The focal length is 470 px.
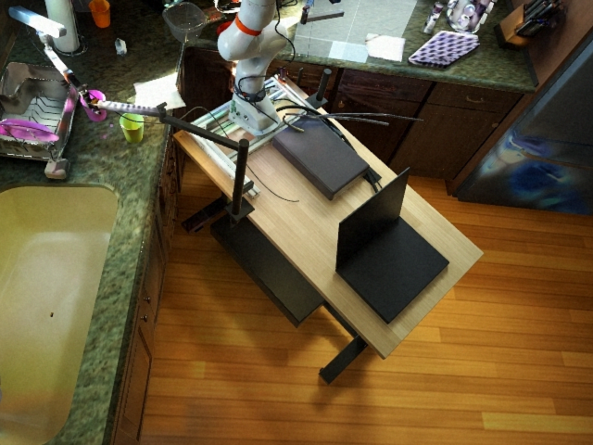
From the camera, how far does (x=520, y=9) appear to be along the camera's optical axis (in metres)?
2.15

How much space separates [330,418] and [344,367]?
245 mm

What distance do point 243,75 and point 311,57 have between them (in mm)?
473

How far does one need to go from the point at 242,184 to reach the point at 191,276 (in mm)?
1040

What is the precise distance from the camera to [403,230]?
1.78 metres

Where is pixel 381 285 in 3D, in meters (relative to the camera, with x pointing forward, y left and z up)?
(1.652, -0.299, -0.221)

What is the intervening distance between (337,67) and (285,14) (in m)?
0.35

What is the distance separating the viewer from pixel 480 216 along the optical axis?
294.1 cm

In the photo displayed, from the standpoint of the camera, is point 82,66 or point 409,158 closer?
point 82,66

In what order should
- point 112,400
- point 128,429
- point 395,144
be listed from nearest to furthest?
point 112,400 < point 128,429 < point 395,144

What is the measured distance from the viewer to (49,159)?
1.52m

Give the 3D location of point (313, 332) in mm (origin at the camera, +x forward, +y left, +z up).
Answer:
(2387, -87, -562)

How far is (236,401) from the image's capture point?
2160 millimetres

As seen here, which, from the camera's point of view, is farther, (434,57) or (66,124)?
(434,57)

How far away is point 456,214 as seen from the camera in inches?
114.76

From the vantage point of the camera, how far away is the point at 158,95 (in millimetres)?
1781

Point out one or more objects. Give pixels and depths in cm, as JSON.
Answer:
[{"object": "laptop", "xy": [381, 253], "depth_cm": 171.5}, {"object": "metal dish rack", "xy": [28, 148], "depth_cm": 147.9}, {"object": "purple patterned slab", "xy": [443, 51], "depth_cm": 217.6}, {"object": "orange cup", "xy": [101, 19], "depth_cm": 186.7}, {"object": "dark utensils", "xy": [548, 8], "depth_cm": 203.4}, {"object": "clear plastic lunchbox container", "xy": [180, 21], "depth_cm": 198.1}]

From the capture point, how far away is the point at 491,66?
7.284 ft
